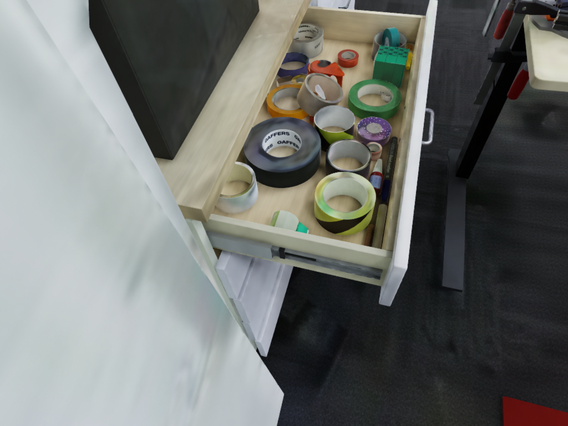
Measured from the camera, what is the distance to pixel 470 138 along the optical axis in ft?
4.61

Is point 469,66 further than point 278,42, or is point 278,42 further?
point 469,66

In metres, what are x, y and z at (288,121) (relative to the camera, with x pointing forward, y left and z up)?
(0.803, -0.009, 0.193)

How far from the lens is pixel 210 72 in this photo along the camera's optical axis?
68.1 cm

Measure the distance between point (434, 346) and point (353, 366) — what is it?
279 mm

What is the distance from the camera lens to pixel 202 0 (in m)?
0.61

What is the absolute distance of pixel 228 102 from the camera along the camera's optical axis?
2.249ft

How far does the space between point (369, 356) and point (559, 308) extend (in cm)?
67.6

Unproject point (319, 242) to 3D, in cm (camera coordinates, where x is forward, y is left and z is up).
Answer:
(59.0, -5.5, -4.6)

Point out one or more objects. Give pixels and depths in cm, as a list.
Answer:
- yellow black tape (360,193): 70.8 cm
- white tape (247,201): 71.6 cm
- packing tape (329,85): 87.0 cm
- drawer (282,272): 116.7 cm
- wide green tape (385,89): 88.6 cm
- black tape roll (284,175): 72.9 cm

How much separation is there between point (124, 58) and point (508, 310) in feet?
4.56

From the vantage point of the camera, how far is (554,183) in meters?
1.61

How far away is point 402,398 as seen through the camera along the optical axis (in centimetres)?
118.1

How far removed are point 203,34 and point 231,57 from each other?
0.13m

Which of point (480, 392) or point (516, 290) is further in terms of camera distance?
point (516, 290)

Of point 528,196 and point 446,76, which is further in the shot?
point 446,76

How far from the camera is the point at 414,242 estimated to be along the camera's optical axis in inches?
58.80

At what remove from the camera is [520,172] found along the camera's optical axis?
1655mm
